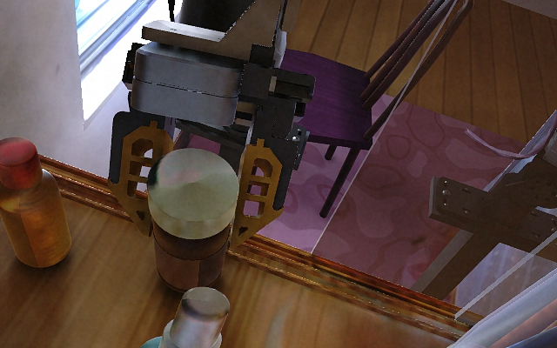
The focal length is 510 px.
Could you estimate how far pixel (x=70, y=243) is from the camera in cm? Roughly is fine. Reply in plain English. Pixel (x=70, y=243) appears at a camera distance of 32 centimeters.
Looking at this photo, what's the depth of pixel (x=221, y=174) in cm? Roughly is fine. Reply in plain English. From the lens, pixel (x=221, y=174) is about 25 centimeters away.
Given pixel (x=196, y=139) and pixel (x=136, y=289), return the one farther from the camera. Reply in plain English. Between pixel (x=196, y=139) and pixel (x=136, y=289), the object deeper in the scene is pixel (x=196, y=139).
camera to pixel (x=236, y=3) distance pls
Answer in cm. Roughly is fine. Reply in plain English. The photo places pixel (x=236, y=3) at a depth of 27 centimeters.
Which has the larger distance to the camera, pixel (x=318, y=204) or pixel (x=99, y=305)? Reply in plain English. Seen from the camera, of pixel (x=318, y=204) and pixel (x=99, y=305) the further one is pixel (x=318, y=204).
